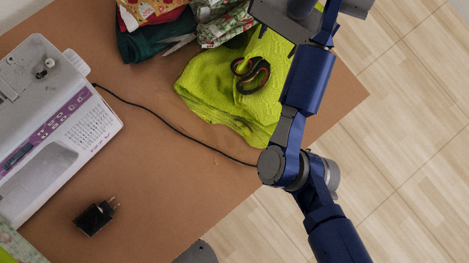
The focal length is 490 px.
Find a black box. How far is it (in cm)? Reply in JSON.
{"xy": [93, 215], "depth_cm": 99.8}
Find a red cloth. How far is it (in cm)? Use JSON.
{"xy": [176, 11], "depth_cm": 108.4}
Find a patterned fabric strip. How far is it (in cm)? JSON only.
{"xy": [28, 255], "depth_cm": 92.9}
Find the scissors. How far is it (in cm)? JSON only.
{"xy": [183, 38], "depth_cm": 110.4}
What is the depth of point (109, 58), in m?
1.09
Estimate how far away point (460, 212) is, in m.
1.96
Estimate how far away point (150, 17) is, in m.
1.05
